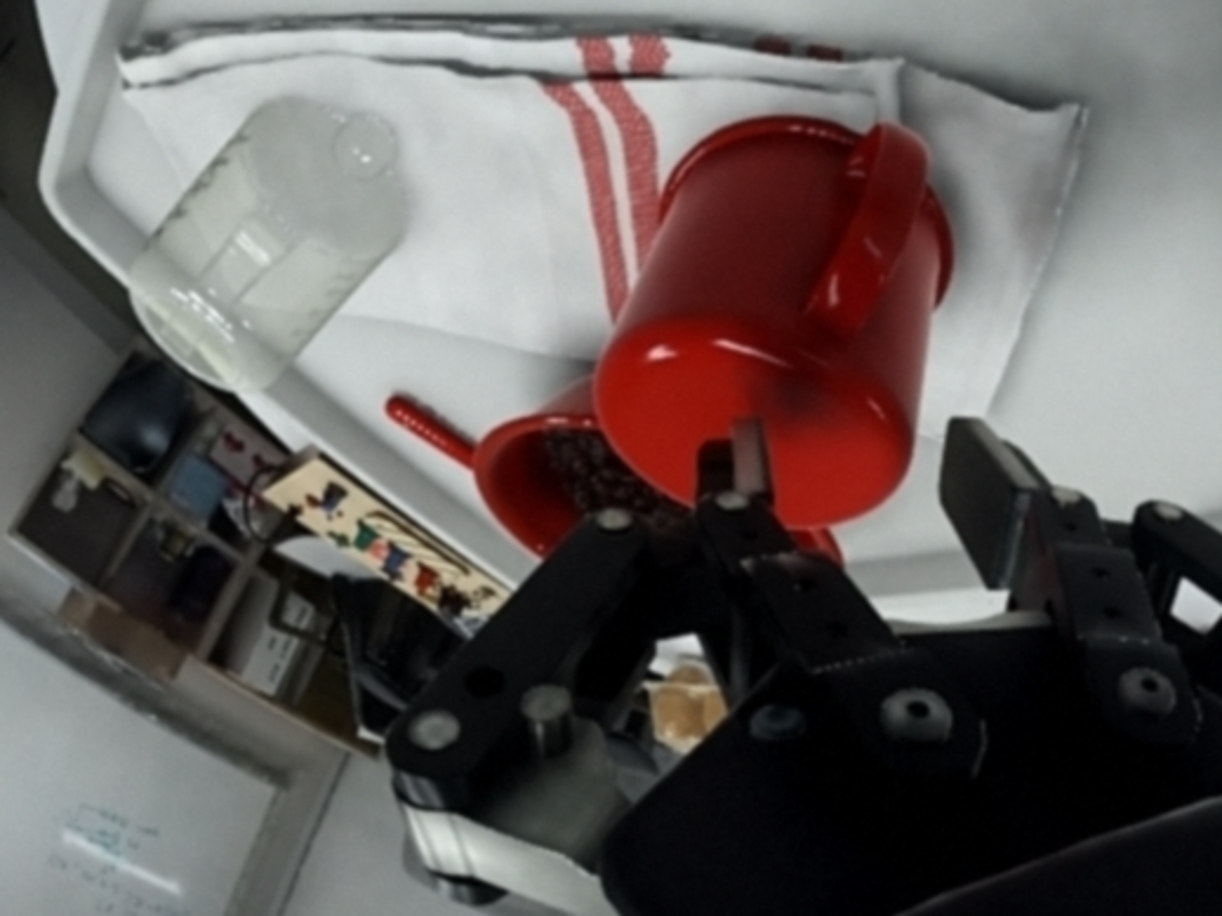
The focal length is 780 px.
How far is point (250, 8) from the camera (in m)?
0.223
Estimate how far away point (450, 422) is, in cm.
41.2
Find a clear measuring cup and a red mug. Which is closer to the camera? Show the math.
Clear measuring cup: pixel (295, 267), depth: about 22.7 cm
Red mug: pixel (761, 283), depth: about 16.3 cm
Compare the depths: 16.3 < 22.7
Closer to the camera: red mug
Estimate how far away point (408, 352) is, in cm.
36.9
